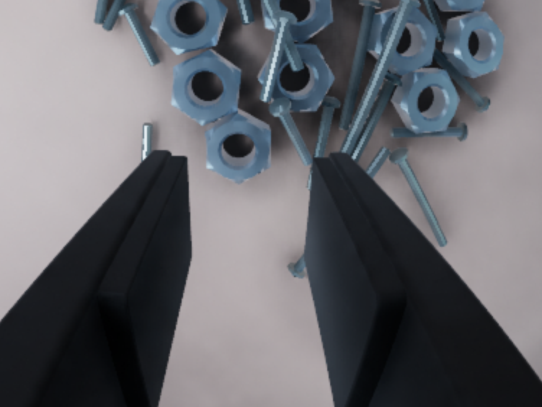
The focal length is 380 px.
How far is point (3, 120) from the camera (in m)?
0.114
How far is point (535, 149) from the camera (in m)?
0.108
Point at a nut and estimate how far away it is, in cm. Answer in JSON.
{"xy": [260, 155], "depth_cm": 10.4}
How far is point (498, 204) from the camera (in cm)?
11.6
